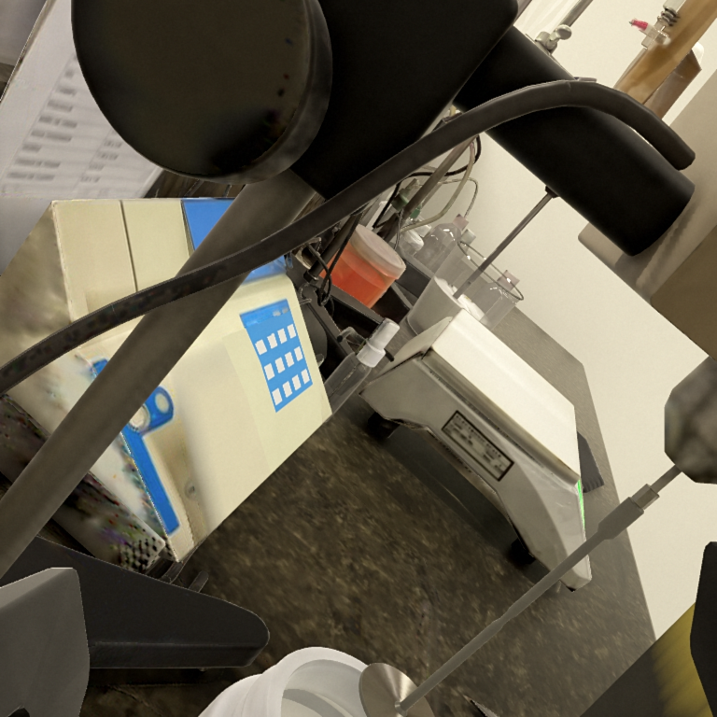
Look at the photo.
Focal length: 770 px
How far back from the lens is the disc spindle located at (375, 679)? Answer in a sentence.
It's 25.6 cm away.
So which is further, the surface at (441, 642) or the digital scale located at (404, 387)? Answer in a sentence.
I'd go with the digital scale located at (404, 387).
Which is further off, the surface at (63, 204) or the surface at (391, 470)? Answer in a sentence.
The surface at (391, 470), it's more distant.
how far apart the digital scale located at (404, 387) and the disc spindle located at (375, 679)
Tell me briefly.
About 48.3 cm, straight-line.
